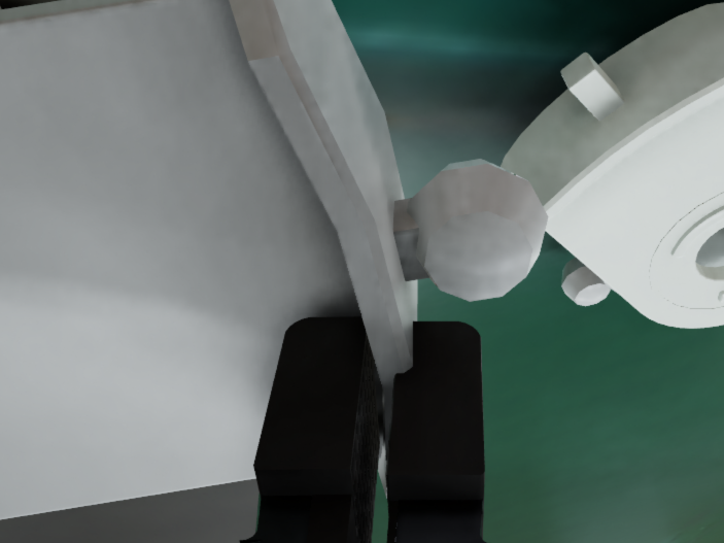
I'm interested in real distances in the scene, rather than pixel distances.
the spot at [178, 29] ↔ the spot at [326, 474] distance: 4 cm
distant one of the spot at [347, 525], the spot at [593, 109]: the spot at [593, 109]
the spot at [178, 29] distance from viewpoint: 7 cm
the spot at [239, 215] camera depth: 8 cm
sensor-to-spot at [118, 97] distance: 7 cm
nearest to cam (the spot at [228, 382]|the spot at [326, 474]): the spot at [326, 474]
